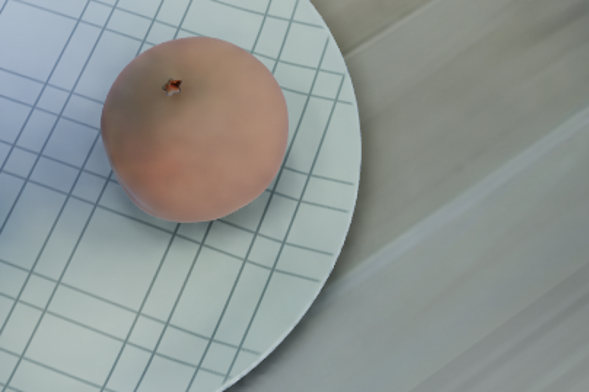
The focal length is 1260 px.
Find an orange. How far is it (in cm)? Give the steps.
Location: (217, 107)
Endpoints: (112, 169), (279, 86)
Span in the image = sqrt((279 - 112)^2 + (169 - 86)^2) = 186 px
Actual span ≈ 7.3 cm
Distance = focal length * actual span / span in the image = 1260 * 7.3 / 186 = 49.5 cm
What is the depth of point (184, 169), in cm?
47.0
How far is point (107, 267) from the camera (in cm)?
50.9
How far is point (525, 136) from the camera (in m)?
0.534
